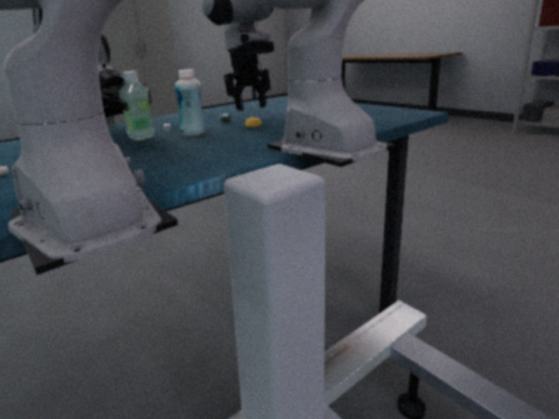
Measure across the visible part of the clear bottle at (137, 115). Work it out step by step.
Real size ≈ 14.0 cm
Endpoints: (131, 80), (141, 139)
Size in pixels = √((141 − 131)² + (139 − 80)²) = 60 px
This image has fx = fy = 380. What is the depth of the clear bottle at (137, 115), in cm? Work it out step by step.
Depth = focal length × real size / size in pixels = 380 × 14.0 / 60 = 88.7 cm
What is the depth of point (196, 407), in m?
1.08
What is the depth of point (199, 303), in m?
1.52
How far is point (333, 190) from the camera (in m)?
2.55
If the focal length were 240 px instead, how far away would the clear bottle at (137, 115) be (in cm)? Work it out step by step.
Depth = focal length × real size / size in pixels = 240 × 14.0 / 60 = 56.0 cm
